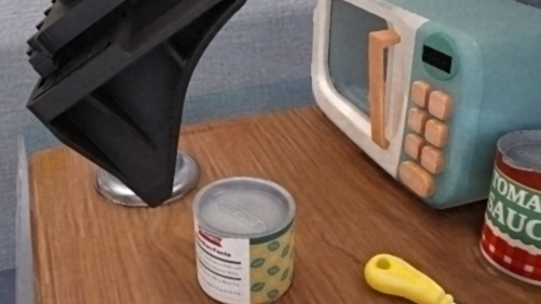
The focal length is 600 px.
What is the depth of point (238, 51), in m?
0.791
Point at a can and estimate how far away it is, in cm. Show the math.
Position in the image: (252, 264)
Edges: (196, 262), (292, 261)
Apparent size = √((292 − 196)² + (262 − 261)²) = 96 px
True size ≈ 6.2 cm
Depth = focal length × true size ÷ apparent size = 600 × 6.2 ÷ 96 = 38.8 cm
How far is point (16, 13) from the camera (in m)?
0.730
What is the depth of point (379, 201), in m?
0.481
